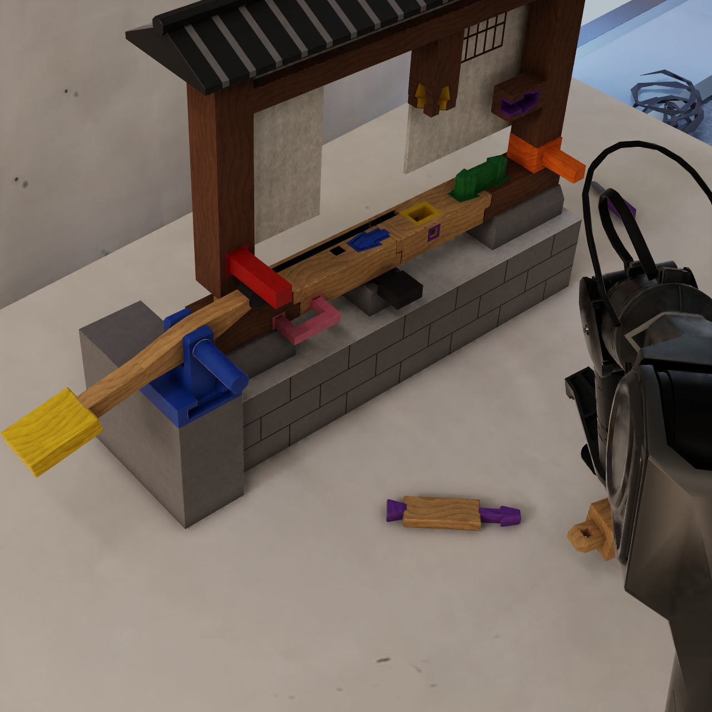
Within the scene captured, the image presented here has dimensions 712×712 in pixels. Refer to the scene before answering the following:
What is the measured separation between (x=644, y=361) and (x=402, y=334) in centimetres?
52.2

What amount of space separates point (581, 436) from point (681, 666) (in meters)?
0.57

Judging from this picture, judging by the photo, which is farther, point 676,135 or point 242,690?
point 676,135

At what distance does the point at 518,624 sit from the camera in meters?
0.91

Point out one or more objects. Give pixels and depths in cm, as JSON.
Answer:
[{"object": "red bar", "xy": [249, 272], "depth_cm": 87.4}, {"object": "wooden beam", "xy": [429, 223], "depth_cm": 102.5}, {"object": "lever", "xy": [46, 424], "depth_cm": 83.1}, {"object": "orange wooden block", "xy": [533, 164], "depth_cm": 107.9}]

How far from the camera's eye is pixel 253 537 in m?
0.95

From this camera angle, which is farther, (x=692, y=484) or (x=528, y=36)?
(x=528, y=36)

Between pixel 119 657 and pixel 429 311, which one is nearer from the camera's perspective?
pixel 119 657

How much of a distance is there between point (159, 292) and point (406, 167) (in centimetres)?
26.5

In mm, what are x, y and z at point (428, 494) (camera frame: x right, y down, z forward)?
(55, 106, 991)

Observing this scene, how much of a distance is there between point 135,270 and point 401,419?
0.30 metres

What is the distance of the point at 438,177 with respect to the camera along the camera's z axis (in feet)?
4.28

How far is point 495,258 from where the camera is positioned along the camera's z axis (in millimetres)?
1087

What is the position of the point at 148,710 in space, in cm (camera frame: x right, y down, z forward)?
(-13.4, 22.9, 84.3)

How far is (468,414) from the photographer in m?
1.06

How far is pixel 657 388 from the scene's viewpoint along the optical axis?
19.35 inches

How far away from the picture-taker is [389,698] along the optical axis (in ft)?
2.81

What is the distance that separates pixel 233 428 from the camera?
92.6 cm
